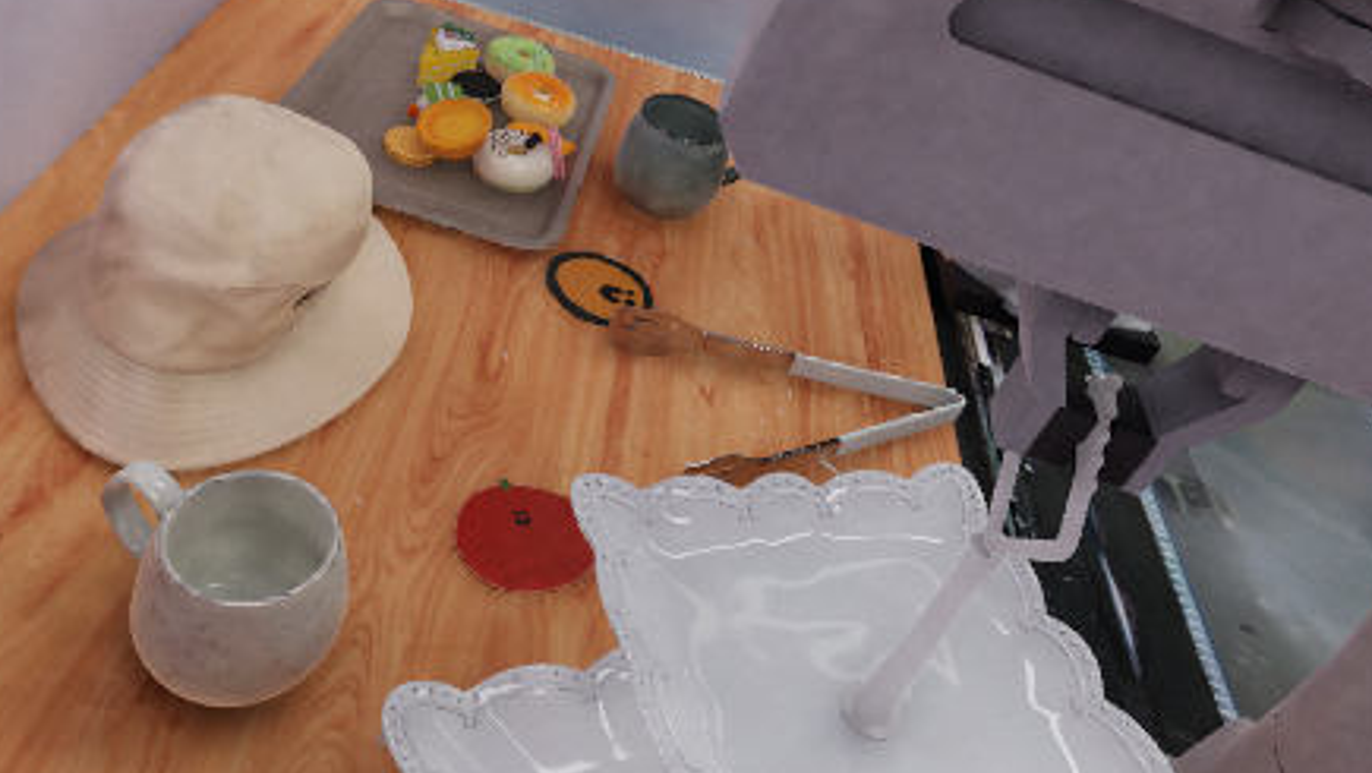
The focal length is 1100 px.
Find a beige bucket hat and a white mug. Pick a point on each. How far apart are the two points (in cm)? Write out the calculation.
Beige bucket hat: pixel (269, 228), depth ~ 63.9 cm
White mug: pixel (231, 534), depth ~ 57.1 cm
Difference across the image ~ 16.0 cm
Depth difference = 63.9 - 57.1 = 6.8 cm
Total distance = sqrt(difference across the image**2 + depth difference**2) = sqrt(16.0**2 + 6.8**2) = 17.4 cm
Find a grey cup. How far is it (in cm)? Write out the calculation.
Location: (667, 181)
Edges: (634, 113), (709, 201)
Size in the image = sqrt((709 - 634)**2 + (201 - 113)**2) = 116 px
Physical size ~ 9.9 cm
Distance = focal length * physical size / size in the image = 1100 * 9.9 / 116 = 93.9 cm
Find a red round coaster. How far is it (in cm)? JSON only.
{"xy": [531, 528], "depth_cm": 66.7}
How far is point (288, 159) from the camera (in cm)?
67.9
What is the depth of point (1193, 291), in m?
0.20
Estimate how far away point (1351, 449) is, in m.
1.03
